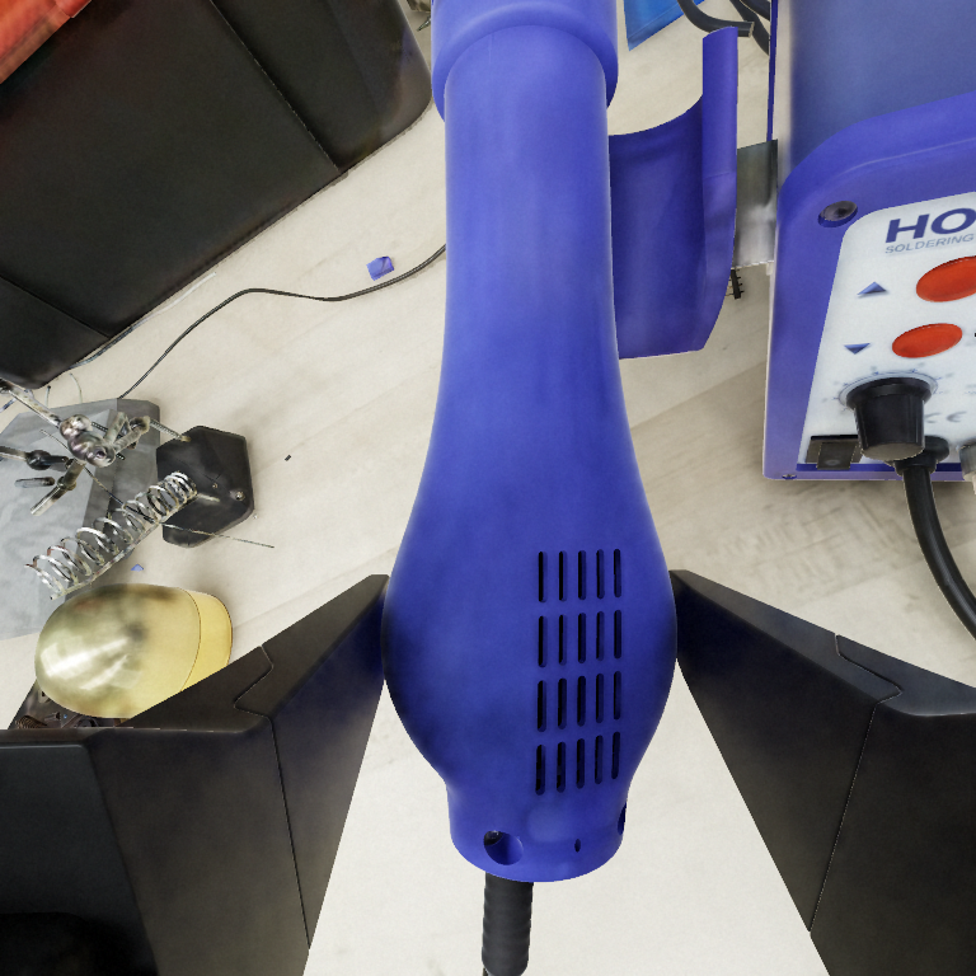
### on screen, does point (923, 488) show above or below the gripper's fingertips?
above

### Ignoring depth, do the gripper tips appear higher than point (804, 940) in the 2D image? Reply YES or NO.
YES

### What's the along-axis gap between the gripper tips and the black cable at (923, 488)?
4.8 centimetres

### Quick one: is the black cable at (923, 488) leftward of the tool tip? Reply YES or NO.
NO

